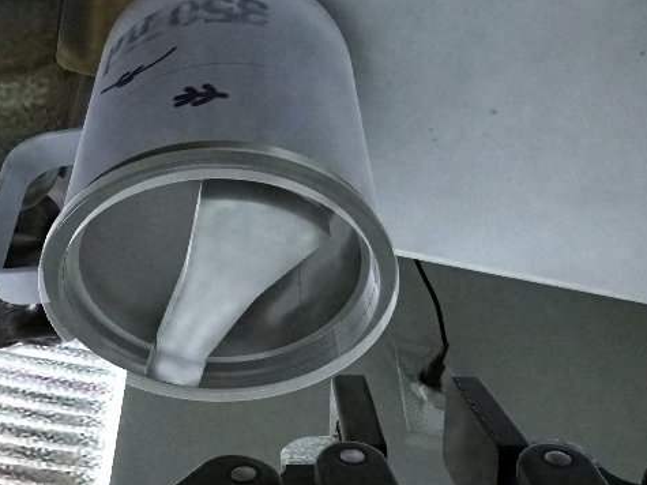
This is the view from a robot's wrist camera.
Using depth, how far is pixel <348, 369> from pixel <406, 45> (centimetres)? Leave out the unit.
56.1
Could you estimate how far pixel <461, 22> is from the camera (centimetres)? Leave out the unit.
25.2
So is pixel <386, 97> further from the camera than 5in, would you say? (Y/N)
Y
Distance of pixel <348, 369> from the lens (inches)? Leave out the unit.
30.7
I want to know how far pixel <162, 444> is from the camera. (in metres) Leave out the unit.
0.641
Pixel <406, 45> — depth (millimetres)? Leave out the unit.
257
